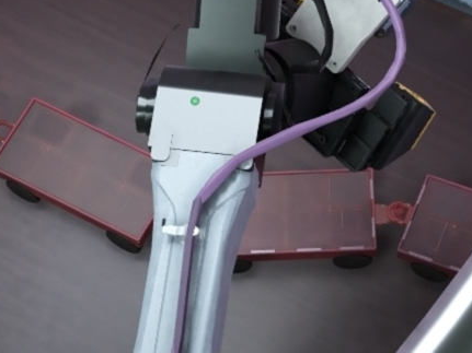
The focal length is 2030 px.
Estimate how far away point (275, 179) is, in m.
1.693
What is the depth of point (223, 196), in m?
1.229
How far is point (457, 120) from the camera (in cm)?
175.6
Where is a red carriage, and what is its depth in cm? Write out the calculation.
Pixel: (39, 149)
Endpoints: (57, 206), (97, 127)
Apparent span = √((97 − 57)² + (206 − 127)²) = 89 px
Real span ≈ 7.6 cm
Depth = focal length × real span ÷ apparent span = 2030 × 7.6 ÷ 89 = 173.3 cm
